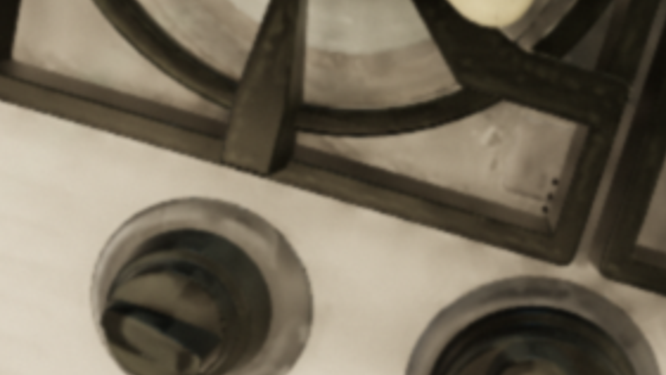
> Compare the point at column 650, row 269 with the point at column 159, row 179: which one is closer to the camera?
That's the point at column 650, row 269.
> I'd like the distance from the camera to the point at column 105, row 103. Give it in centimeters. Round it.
I'd estimate 15 cm.
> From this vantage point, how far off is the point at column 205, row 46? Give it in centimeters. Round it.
It's about 15 cm away.
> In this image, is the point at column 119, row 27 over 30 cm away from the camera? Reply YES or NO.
NO.
